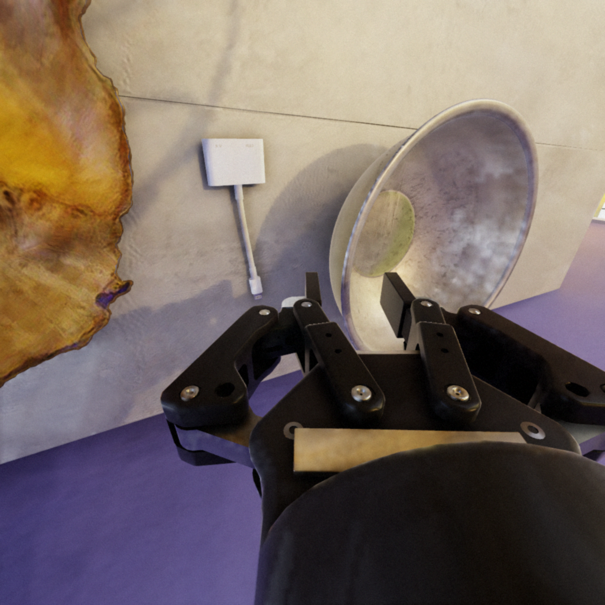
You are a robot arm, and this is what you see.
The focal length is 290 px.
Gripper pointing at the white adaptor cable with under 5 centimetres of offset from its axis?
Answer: nope
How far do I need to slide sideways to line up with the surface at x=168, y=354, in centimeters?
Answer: left: 13.2
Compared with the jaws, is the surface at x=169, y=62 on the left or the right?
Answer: left
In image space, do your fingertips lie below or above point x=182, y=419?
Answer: above
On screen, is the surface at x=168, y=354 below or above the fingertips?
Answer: below
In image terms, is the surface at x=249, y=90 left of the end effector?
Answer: yep
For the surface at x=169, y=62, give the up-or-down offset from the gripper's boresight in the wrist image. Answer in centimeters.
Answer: up: 11.3
